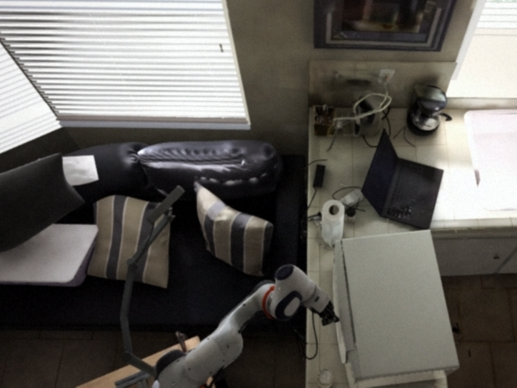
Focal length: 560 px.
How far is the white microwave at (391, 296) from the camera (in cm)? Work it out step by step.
Actual size ≈ 55.3 cm
Endpoints: (383, 234), (402, 382)
Apparent size = √((402 − 383)² + (382 − 234)²) = 149 px
Distance from the camera = focal length × actual size / apparent size = 560 × 55.3 / 149 = 207.8 cm
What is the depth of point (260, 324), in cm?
283.5
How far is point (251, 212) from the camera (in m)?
3.105
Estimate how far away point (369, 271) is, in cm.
212.6
